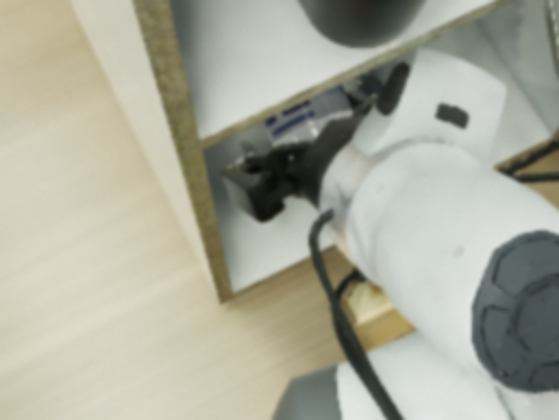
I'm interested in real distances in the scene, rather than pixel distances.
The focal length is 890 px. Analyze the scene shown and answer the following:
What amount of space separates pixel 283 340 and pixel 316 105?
0.604ft

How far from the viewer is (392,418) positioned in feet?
1.41

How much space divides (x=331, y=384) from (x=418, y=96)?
163 mm

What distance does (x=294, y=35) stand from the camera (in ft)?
1.42

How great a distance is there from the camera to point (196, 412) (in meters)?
0.68

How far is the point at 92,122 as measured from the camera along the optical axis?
762mm

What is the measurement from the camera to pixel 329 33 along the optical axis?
42.2cm

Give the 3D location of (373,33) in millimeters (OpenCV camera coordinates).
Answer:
(41, -79, 410)

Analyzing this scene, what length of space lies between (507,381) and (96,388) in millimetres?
390

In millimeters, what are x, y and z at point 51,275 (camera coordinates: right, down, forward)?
(-187, 53, 718)

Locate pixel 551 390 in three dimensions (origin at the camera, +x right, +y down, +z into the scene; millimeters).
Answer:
(117, 79, 394)

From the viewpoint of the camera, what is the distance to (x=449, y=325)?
393mm

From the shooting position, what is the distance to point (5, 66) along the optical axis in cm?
78.0

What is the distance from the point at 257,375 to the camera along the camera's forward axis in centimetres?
69.2

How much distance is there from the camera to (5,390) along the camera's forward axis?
2.256ft
